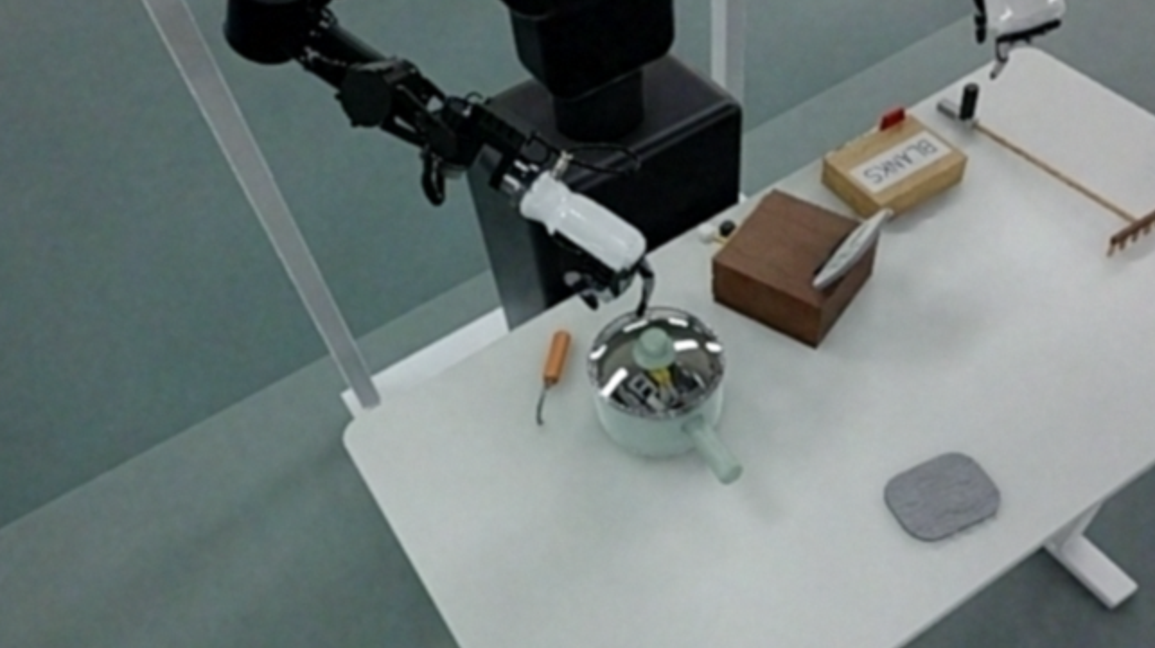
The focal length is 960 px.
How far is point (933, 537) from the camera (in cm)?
103.7
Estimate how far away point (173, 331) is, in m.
2.55
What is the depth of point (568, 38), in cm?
129.0
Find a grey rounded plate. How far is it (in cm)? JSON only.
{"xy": [909, 494], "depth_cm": 107.0}
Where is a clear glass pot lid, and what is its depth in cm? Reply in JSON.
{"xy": [669, 379], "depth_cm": 107.4}
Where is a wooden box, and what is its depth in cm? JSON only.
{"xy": [934, 166], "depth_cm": 130.3}
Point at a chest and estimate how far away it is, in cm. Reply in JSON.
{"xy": [773, 245], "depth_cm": 121.0}
